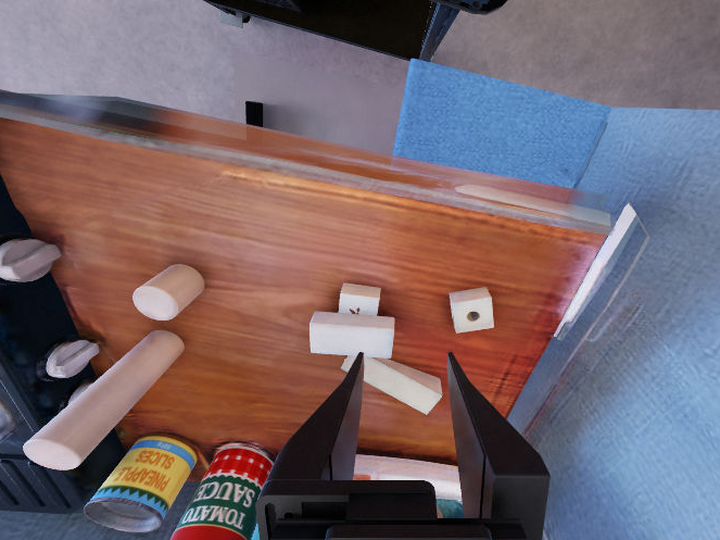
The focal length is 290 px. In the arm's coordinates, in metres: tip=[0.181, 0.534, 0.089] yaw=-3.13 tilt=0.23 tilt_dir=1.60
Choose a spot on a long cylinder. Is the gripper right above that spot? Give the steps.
Long cylinder: at (161, 351)
Where the gripper would land: (404, 300)
Offset right in the picture ≈ -0.196 m
Offset up in the picture ≈ -0.036 m
Picture right, in the arm's axes = (cos(yaw), sin(yaw)) = (cos(-3.13), sin(-3.13)) = (-1.000, -0.012)
Picture up, in the arm's axes = (-sin(yaw), cos(yaw)) = (0.012, -1.000)
Move = offset right × picture right + offset up × picture up = -0.196 × (-1.000, -0.012) + (-0.036) × (0.012, -1.000) = (0.196, 0.038) m
Target = tip + move = (0.181, 0.534) + (0.196, 0.038) = (0.377, 0.572) m
Length of the move = √(0.196² + 0.038²) = 0.200 m
Lined up (within 0.02 m)? 0.200 ≥ 0.02, so no
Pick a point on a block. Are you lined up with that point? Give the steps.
Block: at (365, 298)
Where the gripper would land: (404, 300)
Offset right in the picture ≈ -0.030 m
Offset up in the picture ≈ 0.013 m
Picture right, in the arm's axes = (cos(yaw), sin(yaw)) = (cos(-3.13), sin(-3.13)) = (-1.000, -0.012)
Picture up, in the arm's axes = (-sin(yaw), cos(yaw)) = (0.012, -1.000)
Move = offset right × picture right + offset up × picture up = -0.030 × (-1.000, -0.012) + 0.013 × (0.012, -1.000) = (0.030, -0.013) m
Target = tip + move = (0.181, 0.534) + (0.030, -0.013) = (0.211, 0.521) m
Length of the move = √(0.030² + (-0.013)²) = 0.033 m
Lined up (within 0.02 m)? 0.033 ≥ 0.02, so no
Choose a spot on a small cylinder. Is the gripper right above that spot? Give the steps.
Small cylinder: at (166, 289)
Where the gripper would land: (404, 300)
Offset right in the picture ≈ -0.162 m
Offset up in the picture ≈ 0.031 m
Picture right, in the arm's axes = (cos(yaw), sin(yaw)) = (cos(-3.13), sin(-3.13)) = (-1.000, -0.012)
Picture up, in the arm's axes = (-sin(yaw), cos(yaw)) = (0.012, -1.000)
Move = offset right × picture right + offset up × picture up = -0.162 × (-1.000, -0.012) + 0.031 × (0.012, -1.000) = (0.162, -0.029) m
Target = tip + move = (0.181, 0.534) + (0.162, -0.029) = (0.343, 0.505) m
Length of the move = √(0.162² + (-0.029)²) = 0.165 m
Lined up (within 0.02 m)? 0.165 ≥ 0.02, so no
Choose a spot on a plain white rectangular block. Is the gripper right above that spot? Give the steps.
Plain white rectangular block: at (368, 336)
Where the gripper would land: (404, 300)
Offset right in the picture ≈ -0.027 m
Offset up in the picture ≈ -0.010 m
Picture right, in the arm's axes = (cos(yaw), sin(yaw)) = (cos(-3.13), sin(-3.13)) = (-1.000, -0.012)
Picture up, in the arm's axes = (-sin(yaw), cos(yaw)) = (0.012, -1.000)
Move = offset right × picture right + offset up × picture up = -0.027 × (-1.000, -0.012) + (-0.010) × (0.012, -1.000) = (0.027, 0.010) m
Target = tip + move = (0.181, 0.534) + (0.027, 0.010) = (0.208, 0.544) m
Length of the move = √(0.027² + 0.010²) = 0.029 m
Lined up (within 0.02 m)? 0.029 ≥ 0.02, so no
